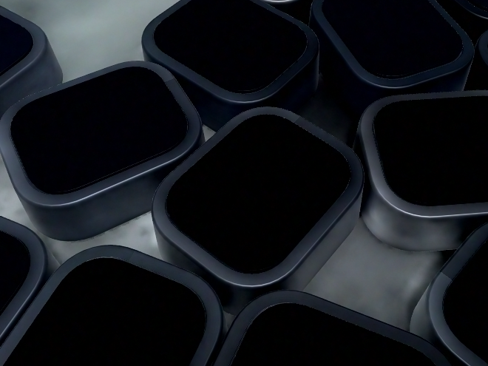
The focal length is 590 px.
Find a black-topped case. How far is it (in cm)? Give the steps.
Pixel: (64, 176)
Edge pixels: (14, 187), (193, 106)
Apparent size = sqrt((193 - 14)^2 + (187 - 106)^2) = 196 px
True size: about 6.1 cm
Depth = focal length * true size / apparent size = 590 * 6.1 / 196 = 18.4 cm
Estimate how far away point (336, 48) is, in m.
0.22
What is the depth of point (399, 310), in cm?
17.8
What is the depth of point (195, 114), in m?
0.20
